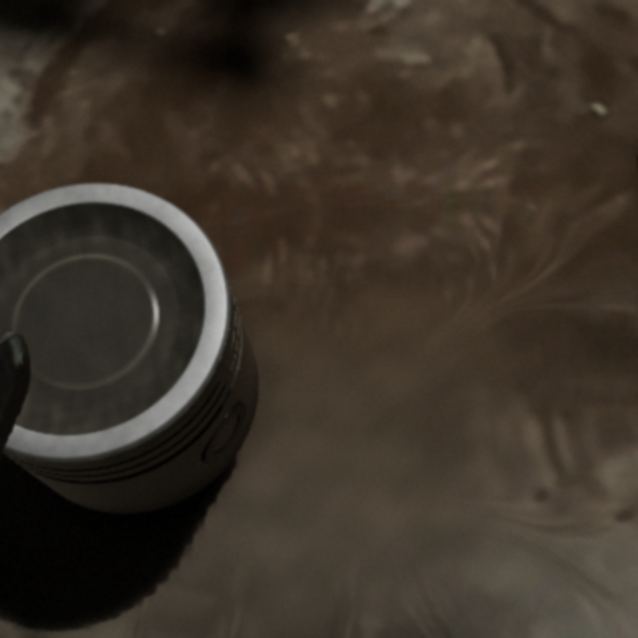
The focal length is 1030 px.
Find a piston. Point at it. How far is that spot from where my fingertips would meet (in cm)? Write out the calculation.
Where the fingertips would meet: pixel (425, 305), depth ≈ 13.7 cm
Piston: pixel (134, 396), depth ≈ 20.5 cm
Ahead = object depth − fingertip depth = 20.5 − 13.7 = 6.8 cm
Right of the fingertips ≈ -5.2 cm
Down from the fingertips ≈ 1.7 cm
Straight-line distance = √(ahead² + right² + down²) = √(6.8² + (-5.2)² + 1.7²) = 8.7 cm
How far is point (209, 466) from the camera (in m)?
0.235
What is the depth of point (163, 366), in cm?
20.7
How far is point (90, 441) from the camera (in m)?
0.198
